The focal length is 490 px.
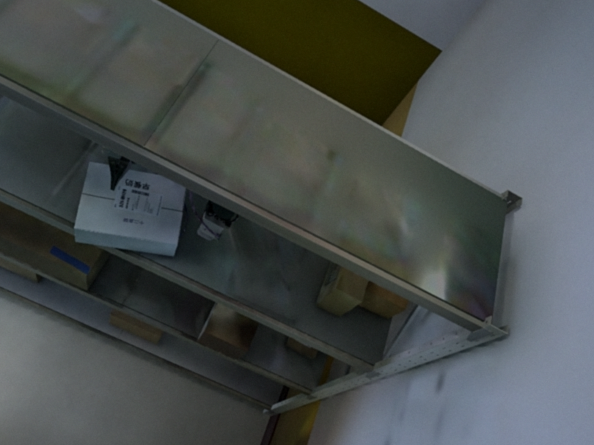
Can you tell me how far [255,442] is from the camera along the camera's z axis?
8.244 feet

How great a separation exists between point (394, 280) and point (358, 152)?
33.0cm

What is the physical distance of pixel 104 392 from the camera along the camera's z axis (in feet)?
7.818

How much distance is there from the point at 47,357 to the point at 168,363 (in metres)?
0.574

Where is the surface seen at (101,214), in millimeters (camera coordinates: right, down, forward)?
(-536, -21, 1354)

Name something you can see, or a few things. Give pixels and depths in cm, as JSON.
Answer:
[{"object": "grey metal rack", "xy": [367, 193], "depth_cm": 114.1}, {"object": "white box", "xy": [155, 215], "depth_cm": 140.3}]

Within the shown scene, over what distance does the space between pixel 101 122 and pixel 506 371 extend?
3.256 feet

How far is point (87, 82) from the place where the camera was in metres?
1.014

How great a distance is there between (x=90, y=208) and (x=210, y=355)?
4.389 feet

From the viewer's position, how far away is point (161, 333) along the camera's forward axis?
2.285 meters

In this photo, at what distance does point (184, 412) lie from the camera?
96.96 inches

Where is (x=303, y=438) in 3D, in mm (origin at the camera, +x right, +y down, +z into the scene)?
(29, 893, 1991)

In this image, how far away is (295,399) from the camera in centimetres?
216.3

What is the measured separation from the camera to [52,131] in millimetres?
1519

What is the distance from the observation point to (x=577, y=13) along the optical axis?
1526 mm

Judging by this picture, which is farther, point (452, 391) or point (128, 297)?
point (128, 297)

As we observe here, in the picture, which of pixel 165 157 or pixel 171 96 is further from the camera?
pixel 171 96

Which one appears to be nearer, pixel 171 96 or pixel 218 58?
pixel 171 96
